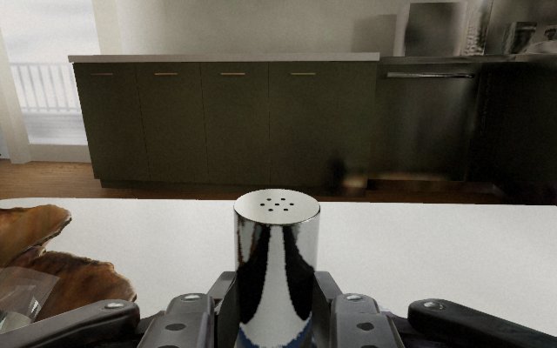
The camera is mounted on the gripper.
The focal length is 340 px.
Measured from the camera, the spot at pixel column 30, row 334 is 6.8 centimeters away.
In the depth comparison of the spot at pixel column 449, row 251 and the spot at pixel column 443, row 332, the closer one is the spot at pixel column 443, row 332.
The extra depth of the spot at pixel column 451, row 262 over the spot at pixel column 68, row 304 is 11.0 centimeters.
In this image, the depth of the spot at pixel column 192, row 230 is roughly 34.6 centimeters.
